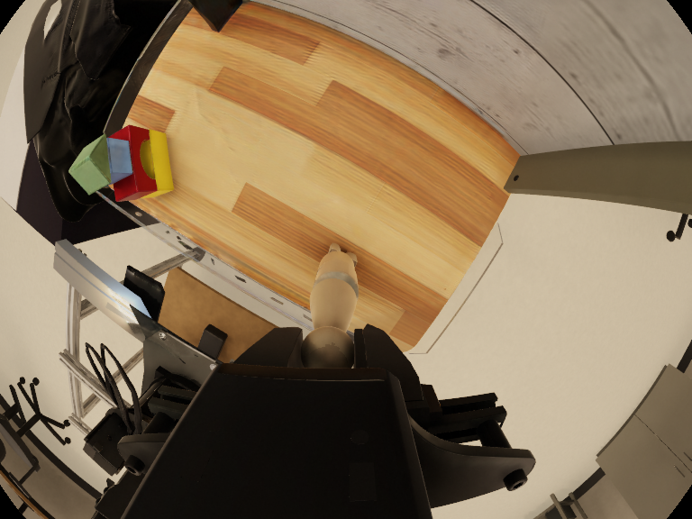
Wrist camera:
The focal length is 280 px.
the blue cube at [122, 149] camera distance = 6 in
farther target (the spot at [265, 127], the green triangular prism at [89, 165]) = the spot at [265, 127]
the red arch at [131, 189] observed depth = 7 in
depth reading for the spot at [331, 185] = 10 in
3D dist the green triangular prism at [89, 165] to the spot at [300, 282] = 8 in
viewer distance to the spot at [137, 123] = 9 in
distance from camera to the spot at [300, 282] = 10 in
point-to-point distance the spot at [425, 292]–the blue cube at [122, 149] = 12 in
